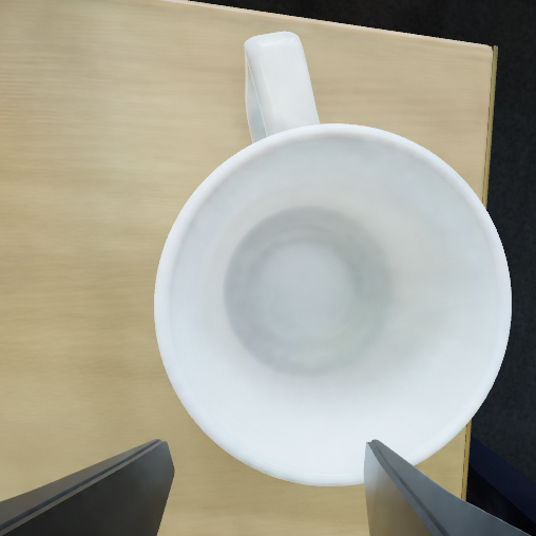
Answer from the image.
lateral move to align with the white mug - Right: 1.2 centimetres
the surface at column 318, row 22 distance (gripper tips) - 18.8 centimetres
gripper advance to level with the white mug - 10.2 centimetres
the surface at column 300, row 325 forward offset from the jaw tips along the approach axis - 9.4 centimetres
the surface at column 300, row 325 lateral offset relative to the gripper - Right: 0.4 centimetres
